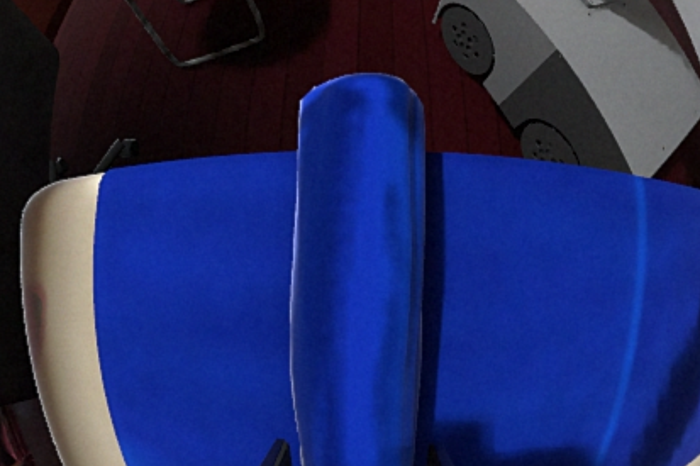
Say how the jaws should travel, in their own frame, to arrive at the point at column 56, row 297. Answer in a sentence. The fingertips will meet the point at column 56, row 297 after a gripper-frame move of 212 millimetres left, 64 millimetres up and 19 millimetres forward.
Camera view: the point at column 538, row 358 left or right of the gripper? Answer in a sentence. To reach the point at column 538, row 358, the hand has to go right.
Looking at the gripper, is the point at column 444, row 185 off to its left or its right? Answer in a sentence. The lateral correction needed for the point at column 444, row 185 is to the right.
